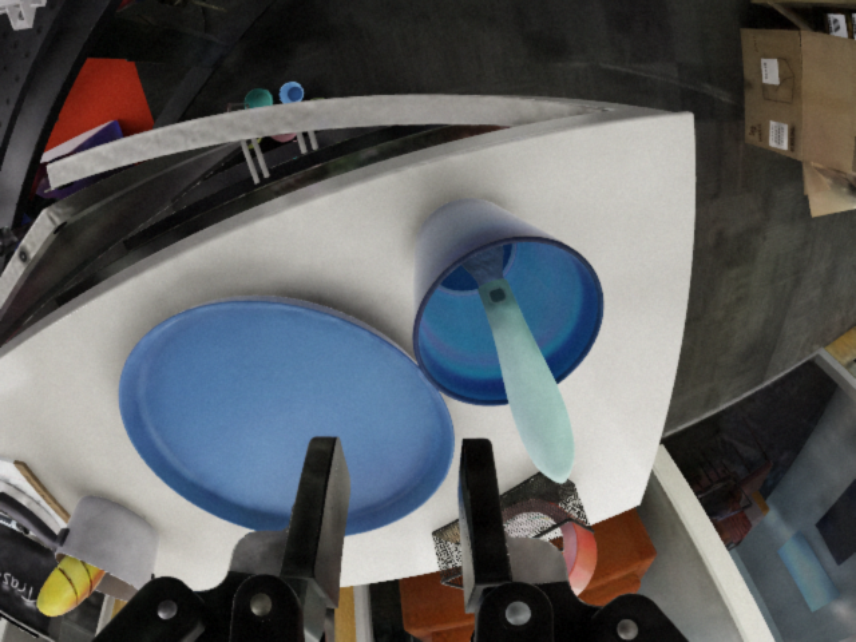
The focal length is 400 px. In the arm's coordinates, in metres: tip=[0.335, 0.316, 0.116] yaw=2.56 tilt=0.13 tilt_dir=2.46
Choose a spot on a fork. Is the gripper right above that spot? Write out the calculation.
Fork: at (519, 372)
Going straight down, the gripper lands at: (381, 253)
Error right in the picture ~ 0.052 m
Error up in the picture ~ -0.022 m
Picture right, in the arm's axes = (cos(yaw), sin(yaw)) = (cos(2.56), sin(2.56)) = (-0.836, 0.549)
Picture up, in the arm's axes = (-sin(yaw), cos(yaw)) = (-0.549, -0.836)
Move = error right * picture right + error up * picture up = 0.052 * (-0.836, 0.549) + (-0.022) * (-0.549, -0.836) = (-0.031, 0.047) m
Goal = tip + move = (0.335, 0.316) + (-0.031, 0.047) = (0.304, 0.363) m
Length of the move = sqrt((-0.031)**2 + 0.047**2) = 0.056 m
Lined up (within 0.02 m)? 0.056 >= 0.02, so no
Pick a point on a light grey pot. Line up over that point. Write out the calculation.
Light grey pot: at (102, 541)
Going straight down, the gripper lands at: (381, 253)
Error right in the picture ~ -0.314 m
Error up in the picture ~ -0.246 m
Picture right, in the arm's axes = (cos(yaw), sin(yaw)) = (cos(2.56), sin(2.56)) = (-0.836, 0.549)
Picture up, in the arm's axes = (-sin(yaw), cos(yaw)) = (-0.549, -0.836)
Move = error right * picture right + error up * picture up = -0.314 * (-0.836, 0.549) + (-0.246) * (-0.549, -0.836) = (0.398, 0.033) m
Goal = tip + move = (0.335, 0.316) + (0.398, 0.033) = (0.733, 0.349) m
Length of the move = sqrt(0.398**2 + 0.033**2) = 0.399 m
Lined up before moving (within 0.02 m)? 0.399 >= 0.02, so no
